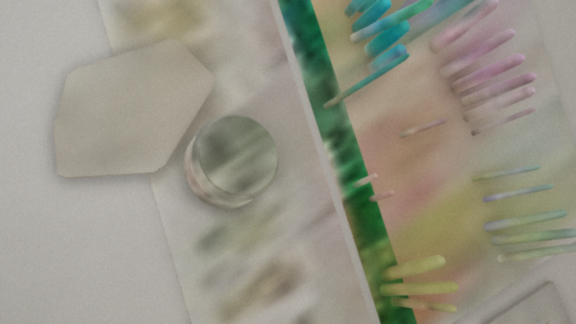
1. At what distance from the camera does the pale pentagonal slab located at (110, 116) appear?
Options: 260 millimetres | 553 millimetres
260 millimetres
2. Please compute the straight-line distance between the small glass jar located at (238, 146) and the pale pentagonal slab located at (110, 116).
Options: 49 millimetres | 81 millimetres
81 millimetres
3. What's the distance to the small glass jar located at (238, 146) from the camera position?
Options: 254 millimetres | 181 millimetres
254 millimetres
